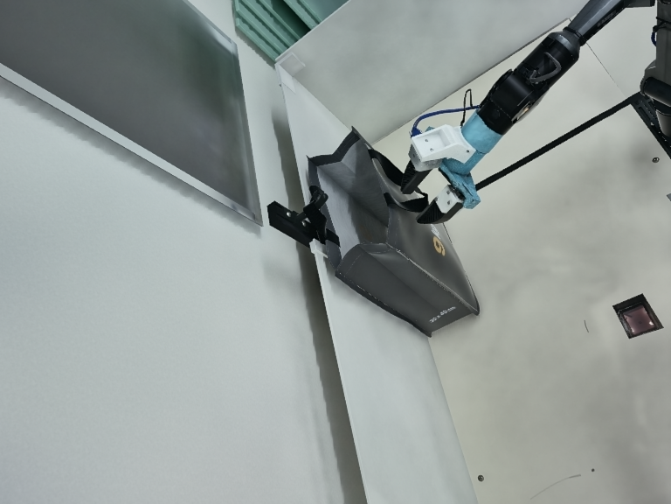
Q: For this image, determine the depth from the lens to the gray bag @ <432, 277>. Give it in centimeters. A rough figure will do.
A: About 99 centimetres
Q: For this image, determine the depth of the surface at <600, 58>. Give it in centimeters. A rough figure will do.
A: About 122 centimetres
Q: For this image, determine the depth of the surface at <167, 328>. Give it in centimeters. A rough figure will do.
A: About 74 centimetres
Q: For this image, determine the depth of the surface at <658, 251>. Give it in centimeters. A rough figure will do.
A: About 100 centimetres
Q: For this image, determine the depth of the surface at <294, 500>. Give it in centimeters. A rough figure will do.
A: About 78 centimetres
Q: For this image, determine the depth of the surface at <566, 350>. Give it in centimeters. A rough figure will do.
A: About 104 centimetres
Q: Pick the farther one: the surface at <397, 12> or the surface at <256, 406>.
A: The surface at <397, 12>
